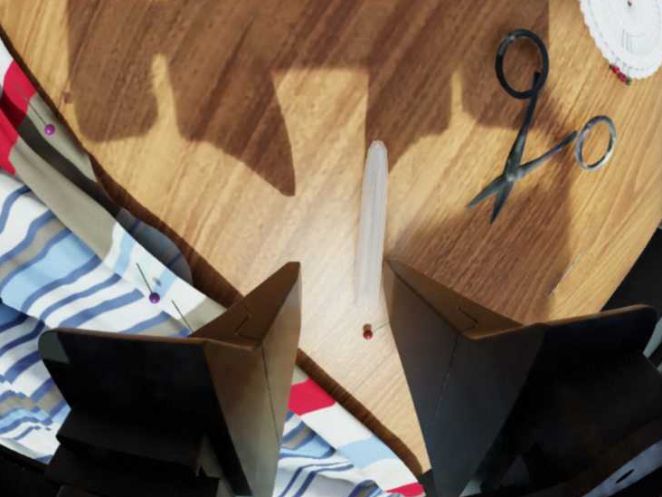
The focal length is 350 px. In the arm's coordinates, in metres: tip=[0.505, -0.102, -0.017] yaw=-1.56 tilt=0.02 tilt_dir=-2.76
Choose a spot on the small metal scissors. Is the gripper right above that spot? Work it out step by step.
Small metal scissors: at (511, 175)
Going straight down, the gripper lands at: (336, 236)
Error right in the image ≈ 0.073 m
Error up in the image ≈ 0.027 m
Image right, in the arm's axes = (cos(yaw), sin(yaw)) = (cos(-1.56), sin(-1.56)) = (0.011, -1.000)
Image up, in the arm's axes = (-sin(yaw), cos(yaw)) = (1.000, 0.011)
Move = error right · image right + error up · image up = 0.073 · (0.011, -1.000) + 0.027 · (1.000, 0.011) = (0.028, -0.073) m
Target = tip + move = (0.505, -0.102) + (0.028, -0.073) = (0.533, -0.175) m
Length of the move = √(0.028² + (-0.073)²) = 0.078 m
Lined up (within 0.02 m)? 0.078 ≥ 0.02, so no
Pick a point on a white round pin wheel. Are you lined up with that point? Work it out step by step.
White round pin wheel: at (647, 38)
Going straight down, the gripper lands at: (336, 236)
Error right in the image ≈ 0.159 m
Error up in the image ≈ 0.106 m
Image right, in the arm's axes = (cos(yaw), sin(yaw)) = (cos(-1.56), sin(-1.56)) = (0.011, -1.000)
Image up, in the arm's axes = (-sin(yaw), cos(yaw)) = (1.000, 0.011)
Move = error right · image right + error up · image up = 0.159 · (0.011, -1.000) + 0.106 · (1.000, 0.011) = (0.108, -0.158) m
Target = tip + move = (0.505, -0.102) + (0.108, -0.158) = (0.613, -0.260) m
Length of the move = √(0.108² + (-0.158)²) = 0.191 m
Lined up (within 0.02 m)? 0.191 ≥ 0.02, so no
